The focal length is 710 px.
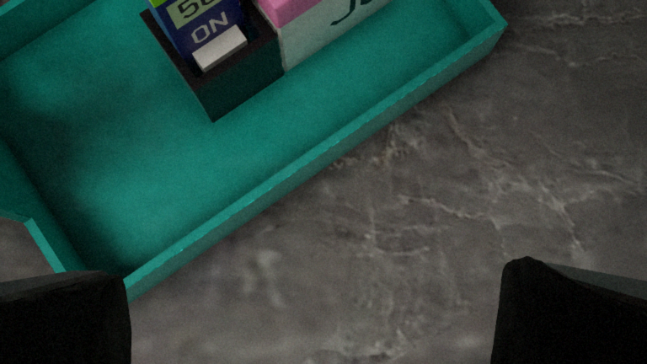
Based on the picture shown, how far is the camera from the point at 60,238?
227mm

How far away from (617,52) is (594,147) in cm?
3.6

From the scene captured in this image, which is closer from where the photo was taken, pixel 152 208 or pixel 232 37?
pixel 232 37

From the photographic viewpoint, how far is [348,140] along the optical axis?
0.740 feet

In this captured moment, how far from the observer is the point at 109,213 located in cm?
23.7

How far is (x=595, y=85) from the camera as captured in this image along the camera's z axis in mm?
250

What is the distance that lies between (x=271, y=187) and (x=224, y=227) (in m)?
0.021

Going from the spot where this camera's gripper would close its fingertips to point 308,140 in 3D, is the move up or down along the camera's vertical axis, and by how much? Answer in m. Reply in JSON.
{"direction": "up", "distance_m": 0.029}

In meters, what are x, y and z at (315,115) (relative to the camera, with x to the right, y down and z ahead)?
(-0.003, -0.023, 0.243)

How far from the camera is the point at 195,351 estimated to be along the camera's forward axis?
0.234 m

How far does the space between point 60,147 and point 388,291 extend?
4.81 inches

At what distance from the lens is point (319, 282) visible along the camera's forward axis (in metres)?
0.238

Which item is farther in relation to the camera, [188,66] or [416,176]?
[416,176]

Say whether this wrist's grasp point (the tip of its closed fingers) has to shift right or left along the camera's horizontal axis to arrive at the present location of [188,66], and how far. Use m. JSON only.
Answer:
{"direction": "left", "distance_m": 0.041}

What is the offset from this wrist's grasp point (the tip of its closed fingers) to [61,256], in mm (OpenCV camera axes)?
(-79, 8, 146)

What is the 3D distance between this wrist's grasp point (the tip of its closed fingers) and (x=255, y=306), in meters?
0.169

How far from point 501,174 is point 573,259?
0.122 ft

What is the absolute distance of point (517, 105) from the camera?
0.815 feet

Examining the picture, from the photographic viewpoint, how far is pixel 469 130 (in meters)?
0.247

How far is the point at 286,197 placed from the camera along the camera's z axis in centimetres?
24.2

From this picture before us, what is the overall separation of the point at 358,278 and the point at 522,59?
9.7cm

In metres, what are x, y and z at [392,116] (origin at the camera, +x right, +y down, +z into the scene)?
(0.023, -0.022, 0.238)

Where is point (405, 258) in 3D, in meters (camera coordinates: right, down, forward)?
(0.028, 0.026, 0.239)

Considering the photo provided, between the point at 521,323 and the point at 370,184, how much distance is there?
179 millimetres
